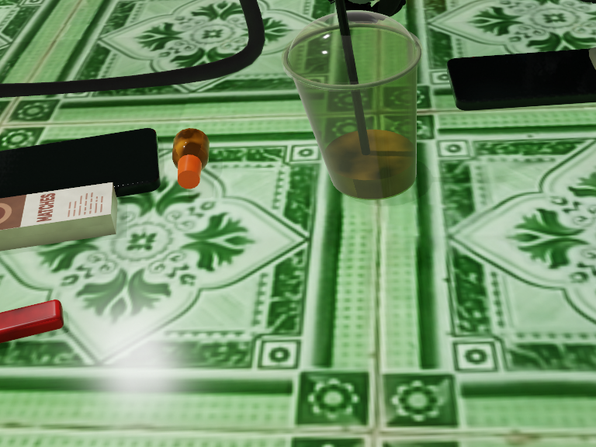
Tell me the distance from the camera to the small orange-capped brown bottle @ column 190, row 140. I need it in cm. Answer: Around 86.3cm
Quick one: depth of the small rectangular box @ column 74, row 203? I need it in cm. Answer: Around 81.4cm
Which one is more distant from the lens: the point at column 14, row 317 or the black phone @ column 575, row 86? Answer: The black phone @ column 575, row 86
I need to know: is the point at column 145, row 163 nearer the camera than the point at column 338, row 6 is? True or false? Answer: False
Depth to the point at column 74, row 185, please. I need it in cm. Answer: Around 86.0cm
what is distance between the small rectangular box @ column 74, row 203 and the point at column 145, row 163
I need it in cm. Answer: Around 9.6cm
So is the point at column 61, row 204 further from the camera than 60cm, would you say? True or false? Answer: True
